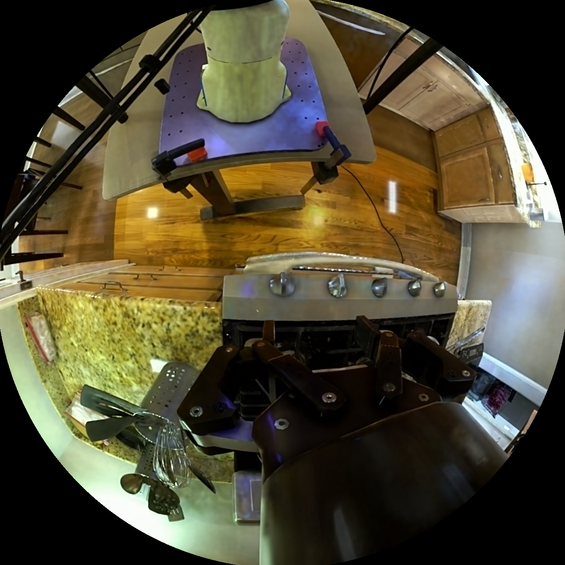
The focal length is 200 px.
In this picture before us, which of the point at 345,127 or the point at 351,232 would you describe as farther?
the point at 351,232

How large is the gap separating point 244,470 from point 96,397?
487 mm

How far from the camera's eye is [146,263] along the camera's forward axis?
117.8 cm

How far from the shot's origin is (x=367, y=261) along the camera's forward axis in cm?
50.5

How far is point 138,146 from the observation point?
0.271m

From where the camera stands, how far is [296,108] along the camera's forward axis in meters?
0.285

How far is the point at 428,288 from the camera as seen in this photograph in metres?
0.480

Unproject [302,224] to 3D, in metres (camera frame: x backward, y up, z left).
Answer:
(-1.288, 0.388, -0.132)

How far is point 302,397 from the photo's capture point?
68 mm

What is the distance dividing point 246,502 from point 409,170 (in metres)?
2.267

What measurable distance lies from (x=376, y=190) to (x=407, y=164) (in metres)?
0.514

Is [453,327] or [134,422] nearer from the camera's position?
[134,422]

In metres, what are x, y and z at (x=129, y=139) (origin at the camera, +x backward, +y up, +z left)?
(-0.261, 0.321, 0.344)

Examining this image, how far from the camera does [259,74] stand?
168 mm

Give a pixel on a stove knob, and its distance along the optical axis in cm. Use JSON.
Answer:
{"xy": [279, 287], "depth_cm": 39.4}

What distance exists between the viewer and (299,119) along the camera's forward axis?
292mm

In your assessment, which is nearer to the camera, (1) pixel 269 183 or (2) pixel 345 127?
(2) pixel 345 127

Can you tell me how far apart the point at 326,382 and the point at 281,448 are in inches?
1.26
